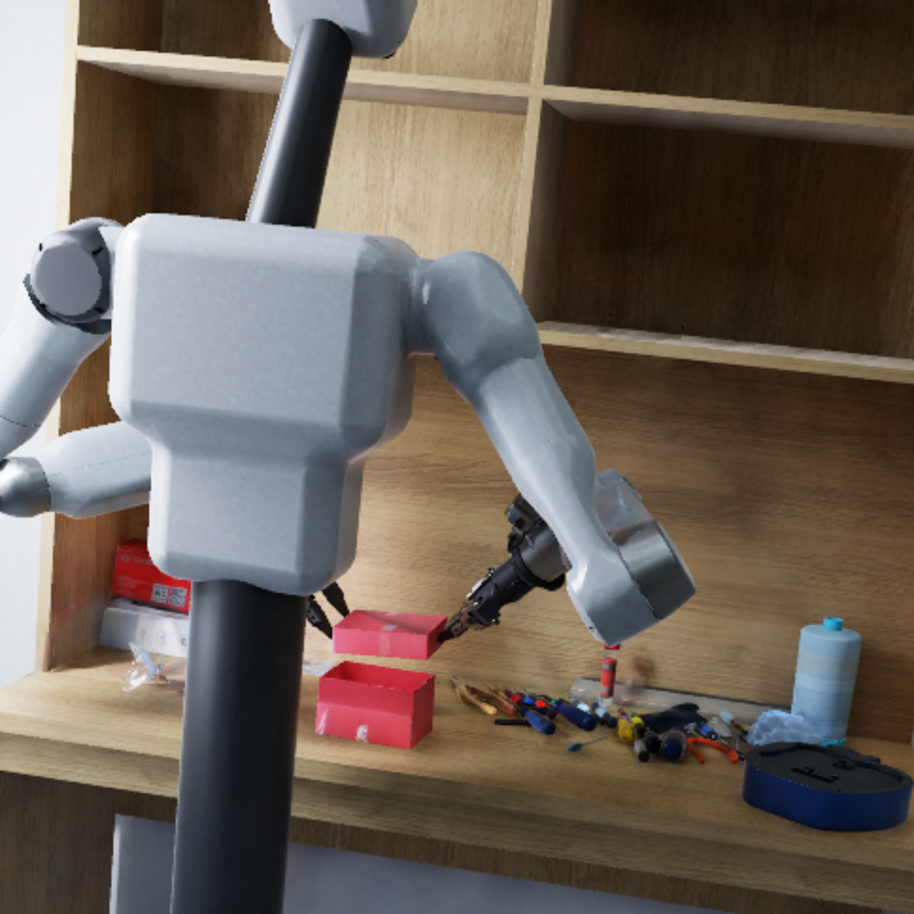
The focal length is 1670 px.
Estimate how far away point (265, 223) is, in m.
1.759
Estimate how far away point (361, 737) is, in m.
2.094
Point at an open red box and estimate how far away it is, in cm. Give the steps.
Location: (384, 703)
Endpoints: (317, 696), (432, 713)
Apparent span = √((432 − 317)² + (713 − 696)²) = 116 px
Real span ≈ 15.4 cm
Distance from the camera = focal length × real span / apparent span = 1670 × 15.4 / 116 = 221.7 cm
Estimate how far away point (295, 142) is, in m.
1.755
